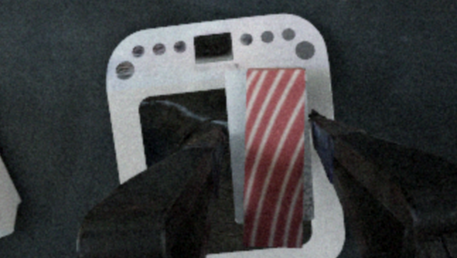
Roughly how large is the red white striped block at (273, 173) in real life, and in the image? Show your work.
Real size: about 7.5 cm
Opposite edges: (272, 246), (275, 68)
Size in pixels = sqrt((275 - 272)^2 + (246 - 68)^2) = 178 px
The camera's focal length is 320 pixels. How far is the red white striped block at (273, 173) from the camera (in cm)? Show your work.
Depth = focal length * real size / size in pixels = 320 * 7.5 / 178 = 13.5 cm
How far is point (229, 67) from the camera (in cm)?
21.9
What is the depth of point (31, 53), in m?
0.253
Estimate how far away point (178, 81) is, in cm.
21.9
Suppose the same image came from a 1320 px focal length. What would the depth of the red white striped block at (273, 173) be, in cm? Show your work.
Depth = focal length * real size / size in pixels = 1320 * 7.5 / 178 = 55.6 cm
